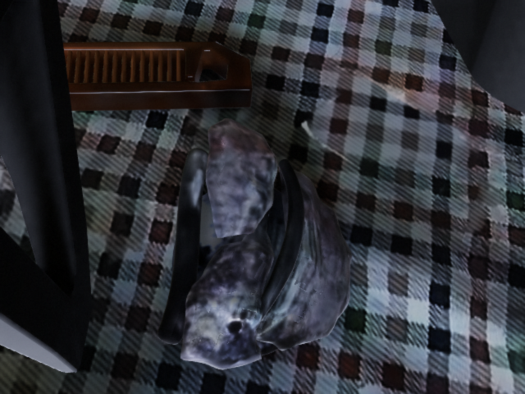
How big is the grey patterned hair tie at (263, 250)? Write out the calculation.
Physical size: about 6.0 cm
Opposite edges: (246, 364), (277, 163)
Size in pixels = sqrt((277 - 246)^2 + (364 - 163)^2) = 203 px
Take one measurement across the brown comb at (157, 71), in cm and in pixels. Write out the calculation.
Physical size: about 2.4 cm
Opposite edges: (157, 42), (157, 109)
Size in pixels = 109 - 42 = 67 px
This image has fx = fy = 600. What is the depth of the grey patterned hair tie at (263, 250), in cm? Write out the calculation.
Distance from the camera = focal length * physical size / size in pixels = 600 * 6.0 / 203 = 17.7 cm
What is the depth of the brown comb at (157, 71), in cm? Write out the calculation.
Distance from the camera = focal length * physical size / size in pixels = 600 * 2.4 / 67 = 21.5 cm
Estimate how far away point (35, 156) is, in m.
0.092
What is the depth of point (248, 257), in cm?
16.2
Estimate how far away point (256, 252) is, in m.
0.161
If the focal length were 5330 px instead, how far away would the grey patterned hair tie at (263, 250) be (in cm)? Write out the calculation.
Distance from the camera = focal length * physical size / size in pixels = 5330 * 6.0 / 203 = 157.5 cm
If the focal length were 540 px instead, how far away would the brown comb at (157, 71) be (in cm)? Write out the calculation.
Distance from the camera = focal length * physical size / size in pixels = 540 * 2.4 / 67 = 19.3 cm
